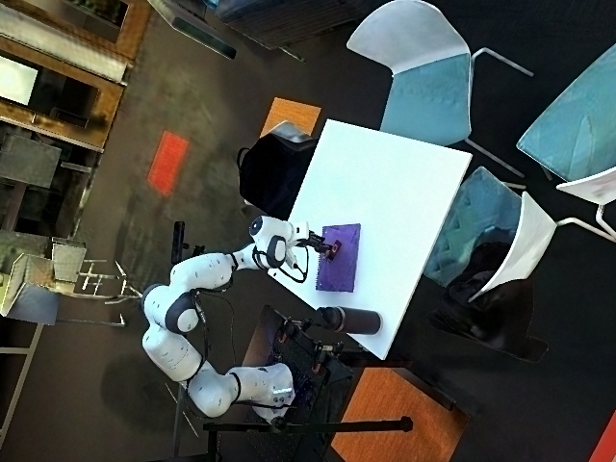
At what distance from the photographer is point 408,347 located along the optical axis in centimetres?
237.3

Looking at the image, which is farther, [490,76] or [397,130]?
[490,76]

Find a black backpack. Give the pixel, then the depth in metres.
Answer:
(263, 172), 2.080 metres

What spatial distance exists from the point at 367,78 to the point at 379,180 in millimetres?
1471

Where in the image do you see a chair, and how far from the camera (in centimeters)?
(418,30), 191.1 centimeters

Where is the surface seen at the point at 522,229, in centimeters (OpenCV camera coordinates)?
(59.9, -0.4, 130.0)

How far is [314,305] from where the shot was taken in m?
1.893

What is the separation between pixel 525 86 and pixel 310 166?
1107mm

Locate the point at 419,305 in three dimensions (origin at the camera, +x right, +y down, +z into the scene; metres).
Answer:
(0.569, 0.382, 2.379)

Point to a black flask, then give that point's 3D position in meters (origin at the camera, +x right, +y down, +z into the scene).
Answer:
[370,320], at (0.210, 0.305, 1.574)

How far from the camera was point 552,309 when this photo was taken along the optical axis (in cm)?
192.1

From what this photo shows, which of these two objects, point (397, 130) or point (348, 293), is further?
point (397, 130)

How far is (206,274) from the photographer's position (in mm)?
1369

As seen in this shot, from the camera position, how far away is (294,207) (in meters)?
2.112

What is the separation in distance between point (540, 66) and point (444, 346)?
4.569ft

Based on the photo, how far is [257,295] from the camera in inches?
132.14

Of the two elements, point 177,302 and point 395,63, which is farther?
point 395,63

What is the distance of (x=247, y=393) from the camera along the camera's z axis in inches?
62.30

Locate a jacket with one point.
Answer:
(507, 320)

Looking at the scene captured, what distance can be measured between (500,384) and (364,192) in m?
1.035

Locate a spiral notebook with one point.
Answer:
[344,269]

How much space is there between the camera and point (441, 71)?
6.587ft
